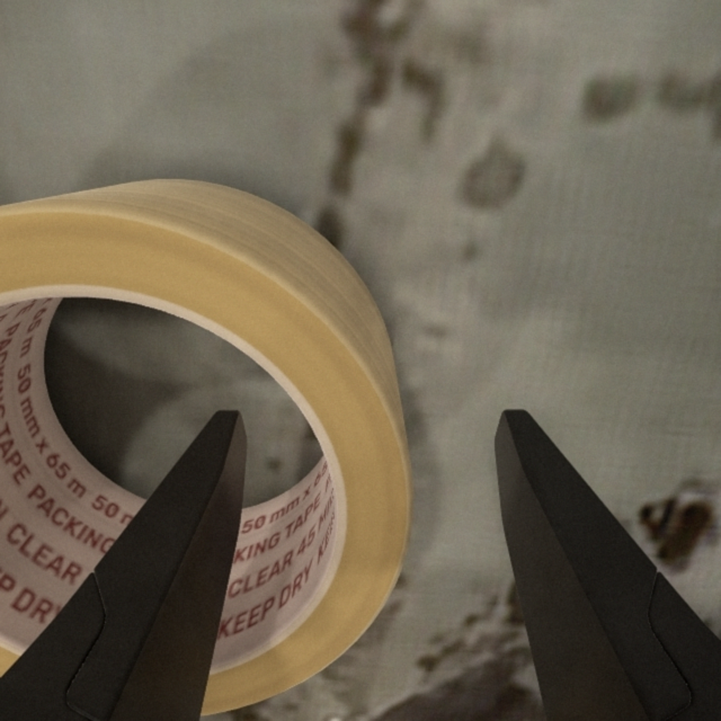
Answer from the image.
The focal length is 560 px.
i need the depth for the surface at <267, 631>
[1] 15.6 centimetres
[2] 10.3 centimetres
2

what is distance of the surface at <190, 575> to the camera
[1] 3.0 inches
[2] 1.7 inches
1

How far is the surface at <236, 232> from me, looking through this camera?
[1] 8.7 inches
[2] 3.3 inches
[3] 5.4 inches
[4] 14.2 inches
2

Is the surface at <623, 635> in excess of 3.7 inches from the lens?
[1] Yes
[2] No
2

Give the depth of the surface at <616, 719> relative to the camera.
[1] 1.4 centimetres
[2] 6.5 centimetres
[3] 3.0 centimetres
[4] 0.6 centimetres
2

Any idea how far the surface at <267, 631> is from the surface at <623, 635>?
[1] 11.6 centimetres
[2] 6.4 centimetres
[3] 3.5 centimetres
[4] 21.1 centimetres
2

